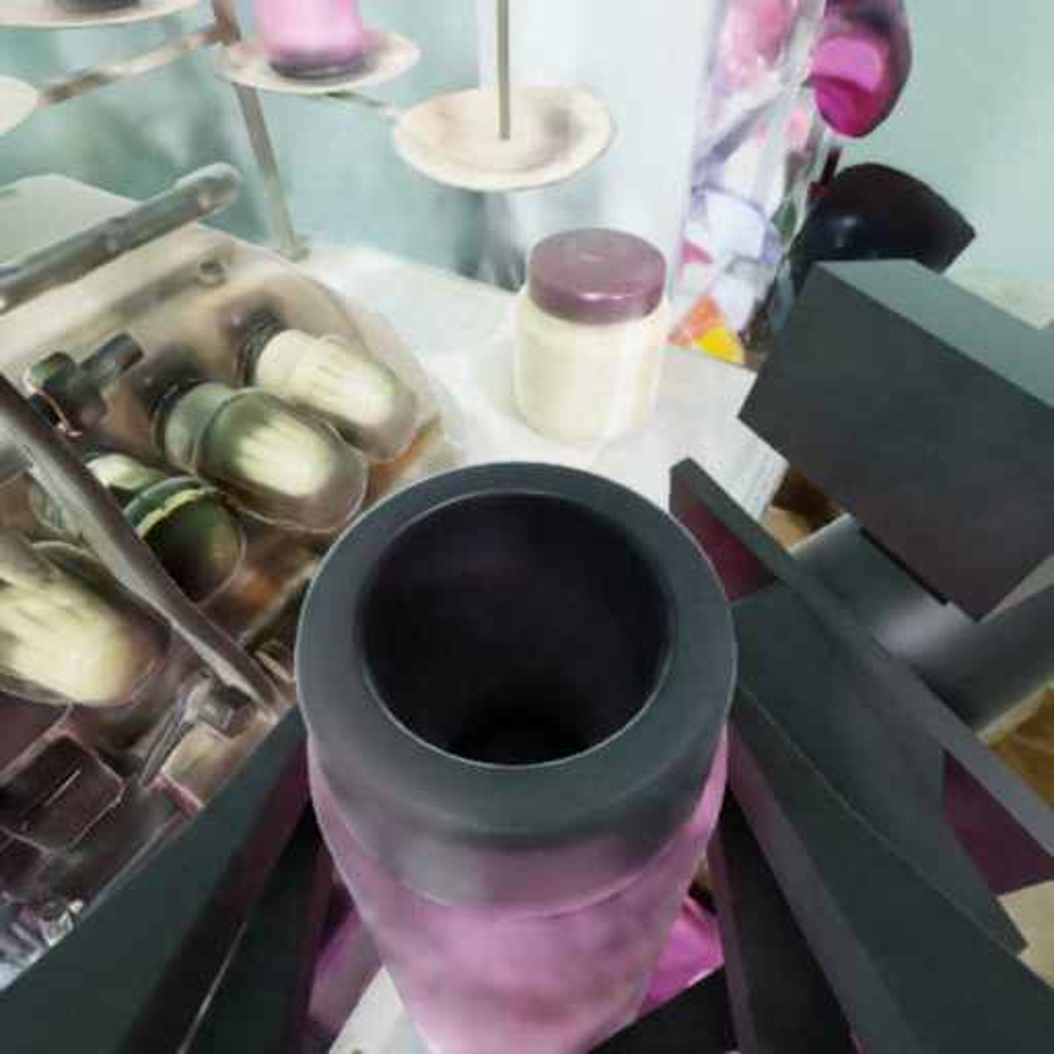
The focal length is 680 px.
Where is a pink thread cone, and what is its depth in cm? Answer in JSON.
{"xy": [468, 651], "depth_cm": 10.1}
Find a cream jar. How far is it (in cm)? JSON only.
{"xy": [602, 394], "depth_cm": 39.6}
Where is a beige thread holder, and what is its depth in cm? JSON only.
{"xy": [552, 147], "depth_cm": 37.5}
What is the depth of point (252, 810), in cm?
7.7
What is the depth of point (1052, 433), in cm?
6.8
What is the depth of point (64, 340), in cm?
16.1
